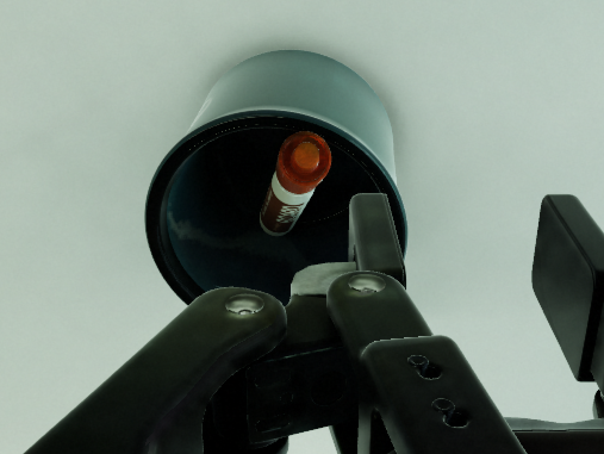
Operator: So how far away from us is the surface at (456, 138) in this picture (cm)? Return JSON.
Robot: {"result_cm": 39.8}
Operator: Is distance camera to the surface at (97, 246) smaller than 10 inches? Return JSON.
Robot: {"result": false}
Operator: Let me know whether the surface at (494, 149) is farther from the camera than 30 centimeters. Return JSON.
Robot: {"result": true}
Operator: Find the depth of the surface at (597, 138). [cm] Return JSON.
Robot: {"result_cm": 39.2}
